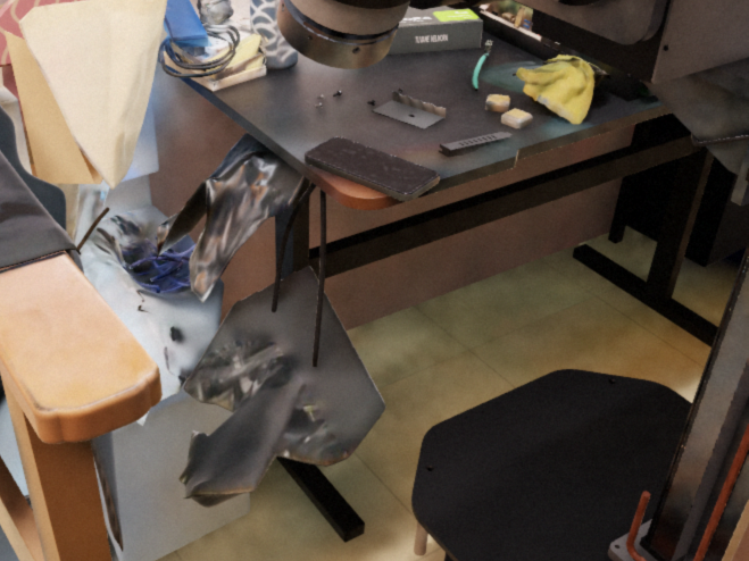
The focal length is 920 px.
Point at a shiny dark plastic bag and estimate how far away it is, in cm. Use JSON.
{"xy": [243, 190], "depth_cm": 125.2}
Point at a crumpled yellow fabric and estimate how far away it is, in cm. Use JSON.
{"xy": [569, 91], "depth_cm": 129.1}
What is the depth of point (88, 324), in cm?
63.6
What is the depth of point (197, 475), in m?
1.21
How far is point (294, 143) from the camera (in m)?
1.23
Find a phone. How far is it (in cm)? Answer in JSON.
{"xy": [329, 155], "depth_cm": 117.9}
